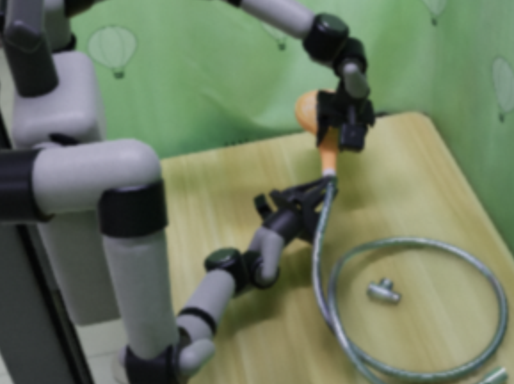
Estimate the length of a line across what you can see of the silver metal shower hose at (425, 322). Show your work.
True span ≈ 30.6 cm
Opposite edges: (311, 267), (492, 355)
Span in the image = √((492 - 311)² + (355 - 267)²) = 201 px
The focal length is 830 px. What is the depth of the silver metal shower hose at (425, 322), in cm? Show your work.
Distance = focal length · true span / span in the image = 830 · 30.6 / 201 = 126.4 cm
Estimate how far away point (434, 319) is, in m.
1.370
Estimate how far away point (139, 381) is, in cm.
107.8
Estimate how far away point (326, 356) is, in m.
1.339
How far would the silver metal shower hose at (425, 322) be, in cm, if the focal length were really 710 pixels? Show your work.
Distance = focal length · true span / span in the image = 710 · 30.6 / 201 = 108.1 cm
